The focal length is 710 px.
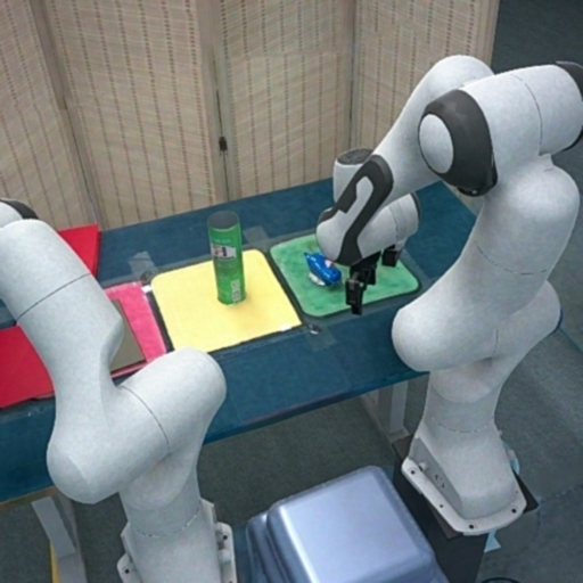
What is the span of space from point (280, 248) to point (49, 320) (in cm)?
91.8

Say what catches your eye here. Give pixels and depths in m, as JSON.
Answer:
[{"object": "green chip can", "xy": [229, 263], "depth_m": 1.509}, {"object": "mat", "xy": [147, 325], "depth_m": 1.551}, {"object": "blue packet", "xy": [328, 277], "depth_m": 1.586}]

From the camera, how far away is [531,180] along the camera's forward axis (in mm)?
800

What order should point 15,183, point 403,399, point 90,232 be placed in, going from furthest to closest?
point 403,399
point 15,183
point 90,232

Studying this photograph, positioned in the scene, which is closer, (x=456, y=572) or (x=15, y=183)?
(x=456, y=572)

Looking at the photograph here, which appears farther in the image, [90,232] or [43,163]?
[43,163]

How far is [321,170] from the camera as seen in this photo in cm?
230.5

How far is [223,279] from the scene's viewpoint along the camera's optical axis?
154.0 cm

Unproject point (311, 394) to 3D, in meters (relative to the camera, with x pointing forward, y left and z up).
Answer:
(1.393, -0.039, -0.201)

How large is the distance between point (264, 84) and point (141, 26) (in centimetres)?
35.4

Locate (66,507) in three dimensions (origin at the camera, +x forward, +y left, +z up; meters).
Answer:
(2.033, 0.640, -0.614)

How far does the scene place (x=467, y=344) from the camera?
0.974 meters

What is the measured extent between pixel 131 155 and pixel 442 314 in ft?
4.421

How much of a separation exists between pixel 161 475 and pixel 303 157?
1420 millimetres

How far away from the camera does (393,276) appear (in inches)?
64.75

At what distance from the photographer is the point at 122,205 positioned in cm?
221.1

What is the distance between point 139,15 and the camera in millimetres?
1751

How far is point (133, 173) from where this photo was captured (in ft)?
6.898
